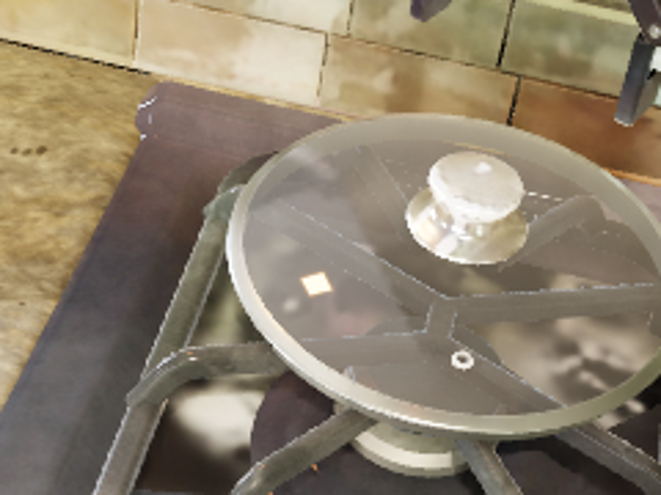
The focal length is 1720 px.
Q: What is the depth value of the clear glass pan lid @ (411, 229) (centimetres)? Just the number.
A: 69.6
Q: How far off is the spot at pixel (420, 485) from whoever took this picture (centimetres)? Just the number.
A: 72.0
Q: What's the depth of the spot at pixel (563, 485) in this frame (centimetres)? Just the number.
A: 74.0
Q: How far back from the lens is the spot at pixel (155, 276) (centimetres)? Just the number.
A: 79.2
Q: Any idea how far the spot at pixel (155, 276) is from the clear glass pan lid @ (411, 229) (centimetres)? Just the number.
A: 14.9
